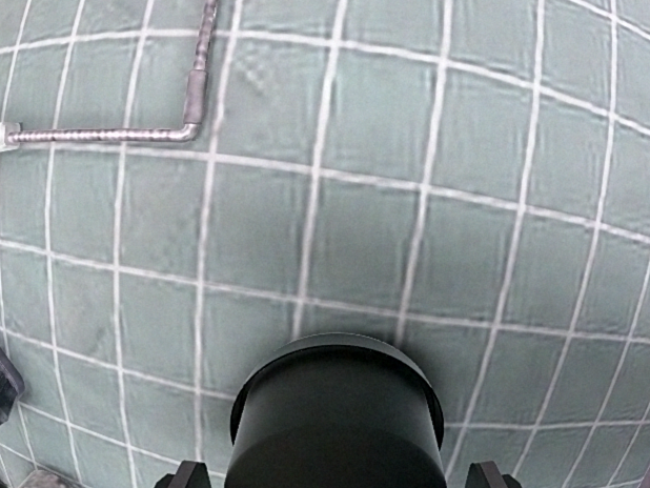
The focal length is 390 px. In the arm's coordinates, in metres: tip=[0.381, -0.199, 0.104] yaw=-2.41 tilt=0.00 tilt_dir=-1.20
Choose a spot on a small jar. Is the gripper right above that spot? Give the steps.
Small jar: pixel (43, 481)
Going straight down, the gripper lands at: (338, 420)
Error right in the image: about -0.174 m
Error up in the image: about -0.064 m
Image right, in the arm's axes = (cos(yaw), sin(yaw)) = (cos(-2.41), sin(-2.41)) = (-0.744, -0.668)
Image up, in the arm's axes = (-sin(yaw), cos(yaw)) = (0.668, -0.744)
Move = error right * image right + error up * image up = -0.174 * (-0.744, -0.668) + (-0.064) * (0.668, -0.744) = (0.087, 0.164) m
Target = tip + move = (0.381, -0.199) + (0.087, 0.164) = (0.468, -0.035) m
Length of the move = sqrt(0.087^2 + 0.164^2) = 0.186 m
Lined up (within 0.02 m)? 0.186 >= 0.02, so no
